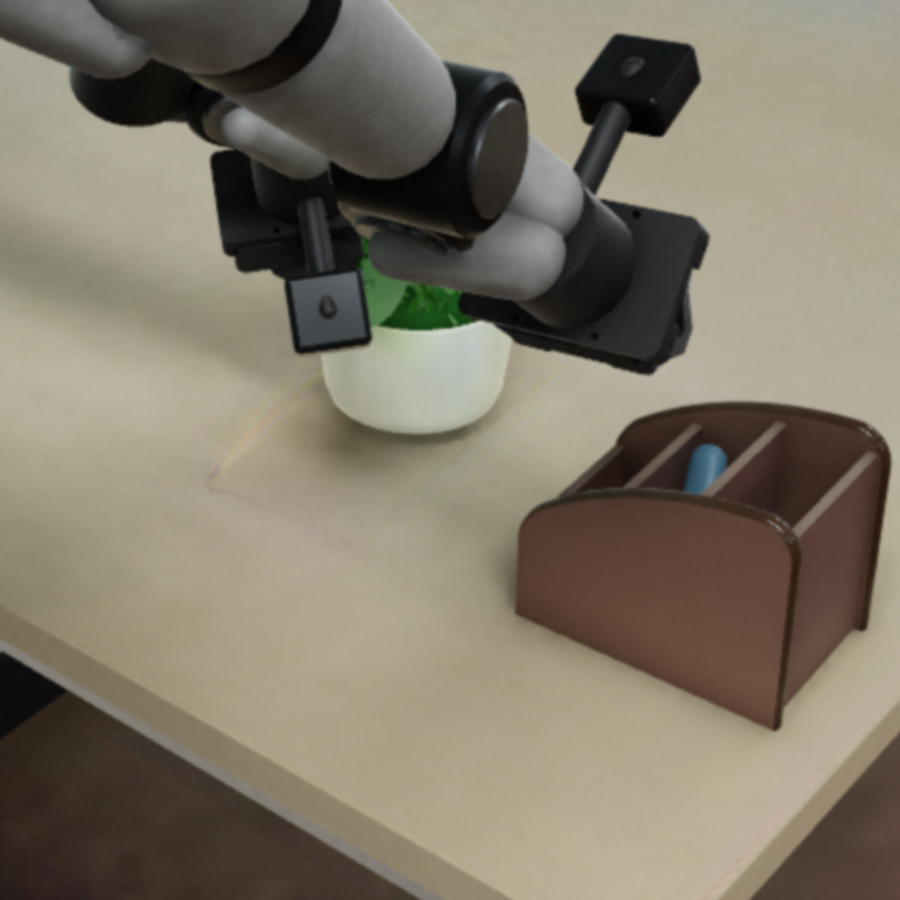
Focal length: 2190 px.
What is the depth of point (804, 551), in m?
1.050
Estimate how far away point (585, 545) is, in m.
1.113
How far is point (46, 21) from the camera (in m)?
0.626
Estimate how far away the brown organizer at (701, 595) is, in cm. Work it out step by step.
Real span ≈ 16.3 cm
Edges: (585, 471), (871, 600)
Apparent span = √((871 − 585)² + (600 − 471)²) = 314 px
Distance from the camera = focal length × real span ÷ apparent span = 2190 × 16.3 ÷ 314 = 113.7 cm
